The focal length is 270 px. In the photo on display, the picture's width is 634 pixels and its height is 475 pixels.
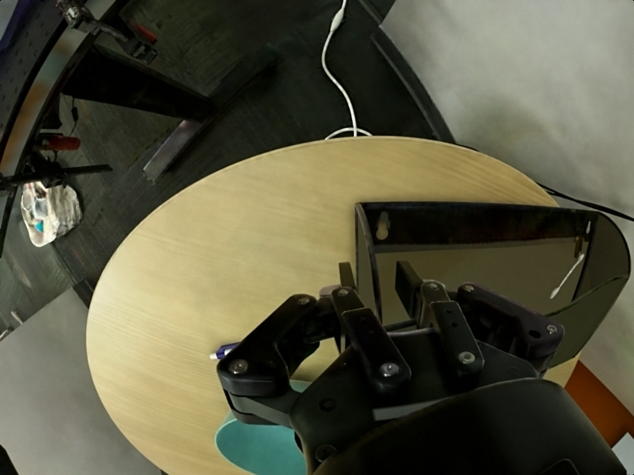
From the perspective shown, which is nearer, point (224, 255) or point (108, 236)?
point (224, 255)

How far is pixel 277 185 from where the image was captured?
21.6 cm

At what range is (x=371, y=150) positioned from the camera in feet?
0.69

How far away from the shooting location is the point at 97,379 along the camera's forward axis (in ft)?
0.94

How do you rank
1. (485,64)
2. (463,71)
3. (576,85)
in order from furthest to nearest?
1. (463,71)
2. (485,64)
3. (576,85)

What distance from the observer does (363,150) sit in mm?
210

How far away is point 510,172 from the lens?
21.7cm

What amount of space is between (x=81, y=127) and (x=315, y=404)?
1.39m

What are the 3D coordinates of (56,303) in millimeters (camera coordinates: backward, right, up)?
(-806, -1180, -297)

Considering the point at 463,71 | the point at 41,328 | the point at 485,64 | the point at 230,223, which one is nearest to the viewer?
the point at 230,223

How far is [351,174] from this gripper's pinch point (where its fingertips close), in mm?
87

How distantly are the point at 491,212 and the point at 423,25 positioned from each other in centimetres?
61.2

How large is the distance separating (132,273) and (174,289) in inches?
2.02

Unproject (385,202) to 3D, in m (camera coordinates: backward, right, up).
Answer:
(-0.220, 0.056, 0.029)

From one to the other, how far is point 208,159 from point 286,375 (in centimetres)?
96.6

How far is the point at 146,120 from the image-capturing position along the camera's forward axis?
842 mm

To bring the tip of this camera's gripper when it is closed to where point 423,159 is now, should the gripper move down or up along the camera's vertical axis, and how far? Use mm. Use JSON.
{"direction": "up", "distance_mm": 90}

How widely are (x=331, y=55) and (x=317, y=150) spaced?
82.8 cm

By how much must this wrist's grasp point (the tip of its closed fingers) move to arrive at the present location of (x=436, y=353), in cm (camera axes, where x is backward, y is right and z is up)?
(8.9, 0.6, -1.6)

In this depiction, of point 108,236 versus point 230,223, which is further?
point 108,236

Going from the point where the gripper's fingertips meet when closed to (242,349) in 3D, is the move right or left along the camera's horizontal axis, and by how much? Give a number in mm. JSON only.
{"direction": "left", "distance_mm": 62}

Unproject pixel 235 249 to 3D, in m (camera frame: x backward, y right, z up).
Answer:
(-0.231, -0.071, -0.011)

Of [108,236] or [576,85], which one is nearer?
[576,85]

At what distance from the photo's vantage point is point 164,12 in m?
0.70

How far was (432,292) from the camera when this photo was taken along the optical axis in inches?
4.64

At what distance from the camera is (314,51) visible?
31.56 inches

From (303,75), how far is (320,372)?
900 millimetres
